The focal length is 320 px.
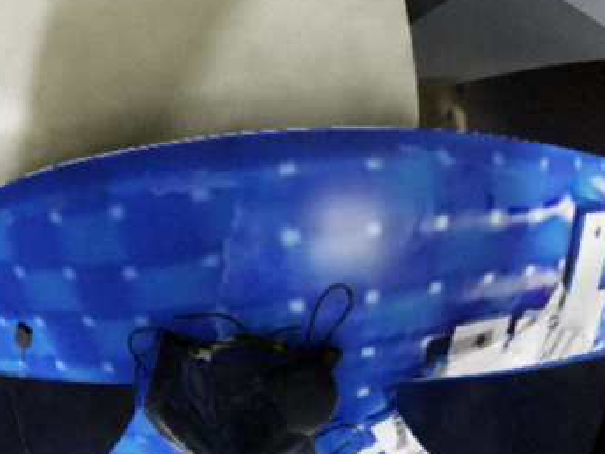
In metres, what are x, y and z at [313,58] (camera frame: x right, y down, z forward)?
(0.006, -0.060, 0.103)

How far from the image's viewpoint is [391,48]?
0.347 feet

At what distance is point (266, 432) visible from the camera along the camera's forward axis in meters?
0.083

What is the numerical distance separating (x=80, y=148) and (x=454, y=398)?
146mm

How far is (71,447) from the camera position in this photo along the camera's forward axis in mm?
44

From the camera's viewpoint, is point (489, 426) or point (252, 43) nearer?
point (489, 426)

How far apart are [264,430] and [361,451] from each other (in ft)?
0.219

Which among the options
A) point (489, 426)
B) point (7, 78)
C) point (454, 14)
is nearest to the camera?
point (489, 426)

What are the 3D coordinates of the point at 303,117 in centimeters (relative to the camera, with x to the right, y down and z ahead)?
(0.1, -3.9, 10.8)

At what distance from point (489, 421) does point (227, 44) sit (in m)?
0.133

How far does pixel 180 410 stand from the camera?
0.272 ft

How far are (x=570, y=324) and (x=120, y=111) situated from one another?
22.3 centimetres

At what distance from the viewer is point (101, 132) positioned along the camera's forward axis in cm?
9.8

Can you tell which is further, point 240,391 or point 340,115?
point 340,115

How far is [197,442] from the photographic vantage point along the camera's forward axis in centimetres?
8.1

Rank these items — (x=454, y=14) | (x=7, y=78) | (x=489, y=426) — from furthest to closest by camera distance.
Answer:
(x=454, y=14) → (x=7, y=78) → (x=489, y=426)

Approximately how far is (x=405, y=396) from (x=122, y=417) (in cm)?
8.6

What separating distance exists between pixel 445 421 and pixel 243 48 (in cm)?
13.0

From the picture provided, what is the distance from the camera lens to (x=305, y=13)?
0.098 meters

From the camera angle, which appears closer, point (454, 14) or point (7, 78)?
point (7, 78)

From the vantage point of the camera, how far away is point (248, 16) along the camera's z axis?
9.6 centimetres

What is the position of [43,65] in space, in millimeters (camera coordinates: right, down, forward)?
(-100, -69, 86)

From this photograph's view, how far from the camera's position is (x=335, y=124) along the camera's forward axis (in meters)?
0.110
